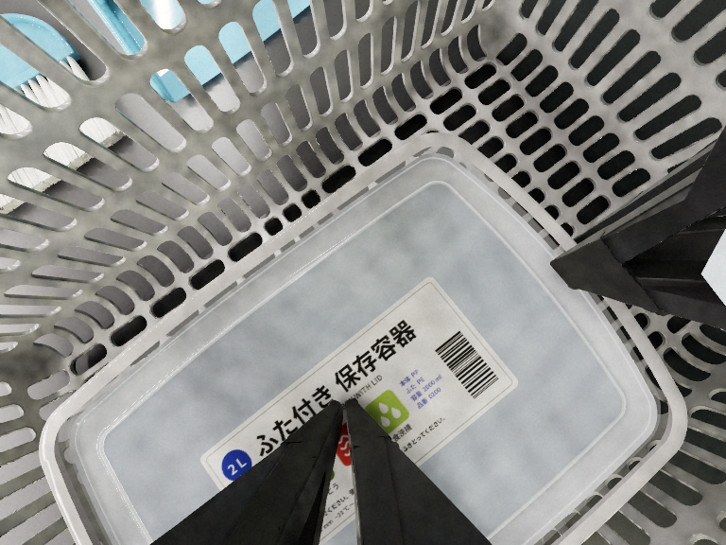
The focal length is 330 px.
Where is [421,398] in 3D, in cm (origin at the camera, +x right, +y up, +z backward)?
(2.2, -4.8, -12.4)

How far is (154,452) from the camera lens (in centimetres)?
12.3

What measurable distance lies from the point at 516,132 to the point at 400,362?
0.187 metres

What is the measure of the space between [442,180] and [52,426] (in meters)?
0.171

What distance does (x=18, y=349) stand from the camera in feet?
0.607

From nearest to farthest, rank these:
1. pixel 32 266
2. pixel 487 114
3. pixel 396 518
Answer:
pixel 396 518 → pixel 32 266 → pixel 487 114

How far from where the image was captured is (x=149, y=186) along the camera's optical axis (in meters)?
0.156

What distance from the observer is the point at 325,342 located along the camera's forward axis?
126mm

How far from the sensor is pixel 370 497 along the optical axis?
0.070 m

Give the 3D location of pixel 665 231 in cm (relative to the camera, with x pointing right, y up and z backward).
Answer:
(7.1, 1.0, -7.7)

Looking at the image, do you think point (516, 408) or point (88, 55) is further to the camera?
point (88, 55)

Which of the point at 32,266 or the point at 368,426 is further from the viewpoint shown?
the point at 32,266

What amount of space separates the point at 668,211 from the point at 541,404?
0.264 ft

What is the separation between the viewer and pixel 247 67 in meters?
0.230

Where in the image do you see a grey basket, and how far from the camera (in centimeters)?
[202,30], 11.6 centimeters

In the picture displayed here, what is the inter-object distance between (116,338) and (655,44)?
346mm

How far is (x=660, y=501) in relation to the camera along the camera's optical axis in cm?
15.2

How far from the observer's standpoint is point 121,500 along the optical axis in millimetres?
123
